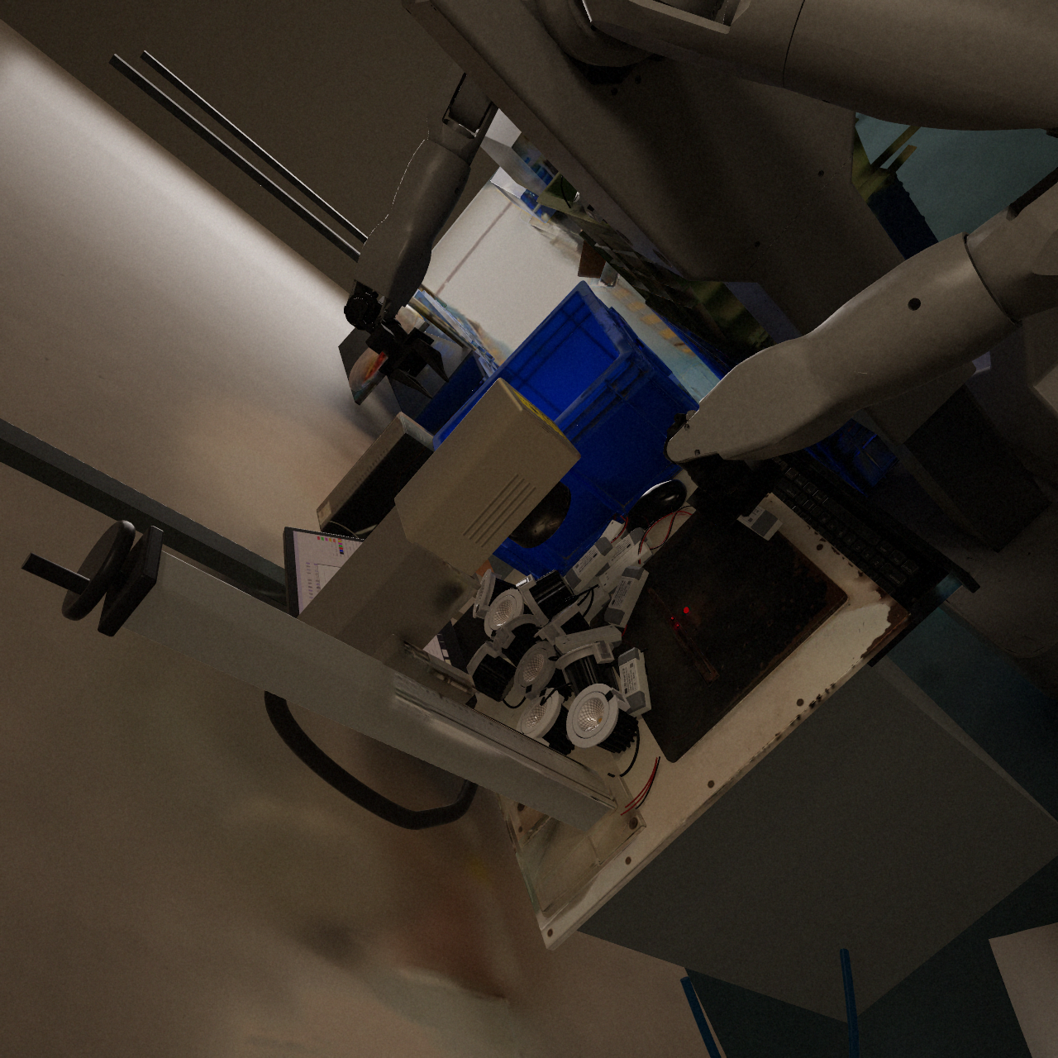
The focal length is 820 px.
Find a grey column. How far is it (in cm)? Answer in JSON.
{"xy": [268, 642], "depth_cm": 77.8}
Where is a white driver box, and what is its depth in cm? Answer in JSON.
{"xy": [621, 607], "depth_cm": 119.9}
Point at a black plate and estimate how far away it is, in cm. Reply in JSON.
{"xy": [780, 603], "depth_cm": 102.8}
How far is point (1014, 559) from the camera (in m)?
1.419
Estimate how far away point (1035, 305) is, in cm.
65.9
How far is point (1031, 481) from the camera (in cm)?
138.7
